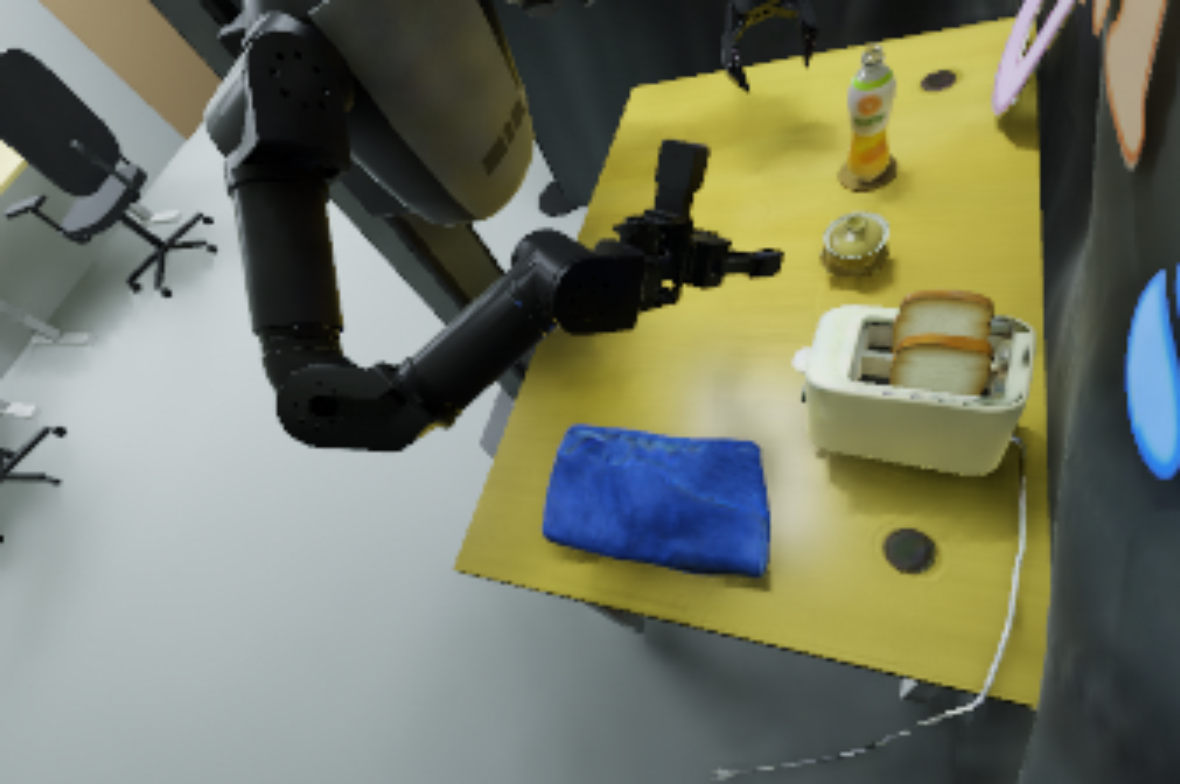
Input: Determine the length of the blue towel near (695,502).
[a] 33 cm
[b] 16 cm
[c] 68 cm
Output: a
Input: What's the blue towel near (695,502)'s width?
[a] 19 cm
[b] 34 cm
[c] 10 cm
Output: a
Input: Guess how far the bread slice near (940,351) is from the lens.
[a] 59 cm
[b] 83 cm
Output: a
